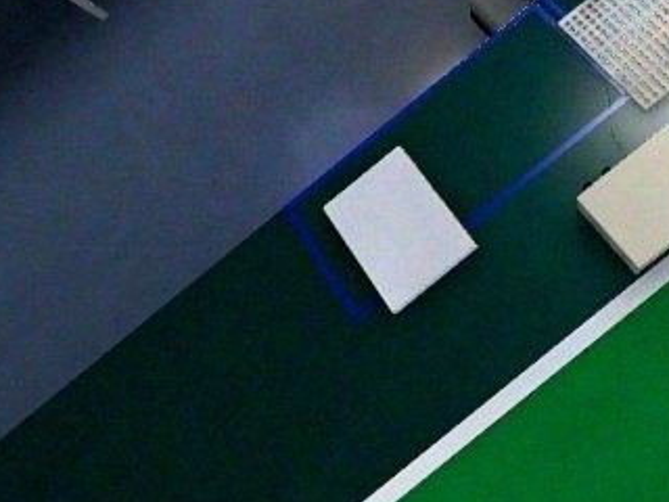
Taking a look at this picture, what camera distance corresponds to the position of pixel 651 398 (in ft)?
2.818

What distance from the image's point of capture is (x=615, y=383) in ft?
2.942

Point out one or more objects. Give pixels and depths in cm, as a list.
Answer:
- beige instrument box (642, 185): 83.5 cm

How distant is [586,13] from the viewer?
1.016 metres

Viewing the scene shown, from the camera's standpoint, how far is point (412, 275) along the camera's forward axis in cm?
112.0

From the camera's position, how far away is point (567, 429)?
0.935 m

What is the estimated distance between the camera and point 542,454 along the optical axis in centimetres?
95.4
